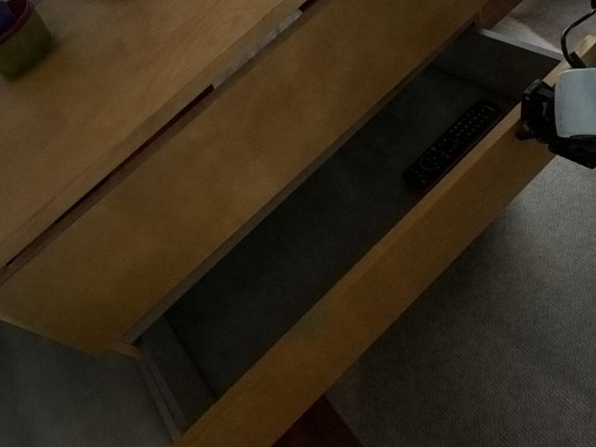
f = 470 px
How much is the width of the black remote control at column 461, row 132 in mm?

51 mm.

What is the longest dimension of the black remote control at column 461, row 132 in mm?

218 mm.

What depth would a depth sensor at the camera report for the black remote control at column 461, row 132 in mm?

822 mm.

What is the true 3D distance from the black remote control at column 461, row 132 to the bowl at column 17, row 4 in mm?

750 mm.

